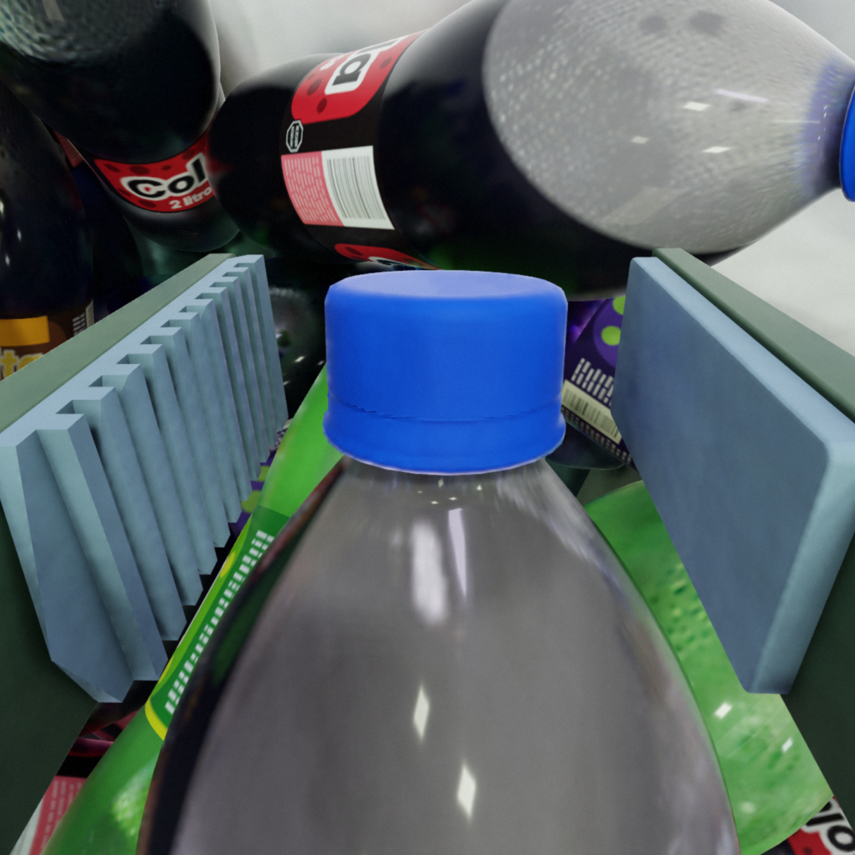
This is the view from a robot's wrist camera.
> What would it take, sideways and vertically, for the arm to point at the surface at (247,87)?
Move 9.7 centimetres left and 3.0 centimetres up to align with the surface at (247,87).
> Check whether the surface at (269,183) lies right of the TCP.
No.
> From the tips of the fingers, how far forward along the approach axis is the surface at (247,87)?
24.2 centimetres in the pointing direction.
